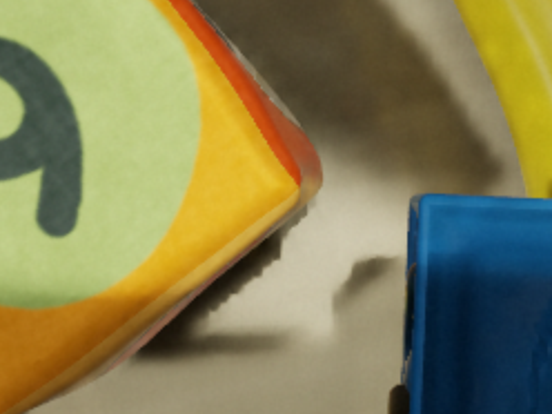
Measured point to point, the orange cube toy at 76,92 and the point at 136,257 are 3 centimeters apart.
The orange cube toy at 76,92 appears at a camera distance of 20 centimeters.
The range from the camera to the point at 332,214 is 28 centimeters.
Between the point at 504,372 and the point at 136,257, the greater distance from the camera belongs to the point at 136,257.
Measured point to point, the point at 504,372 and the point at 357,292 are 13 centimeters apart.
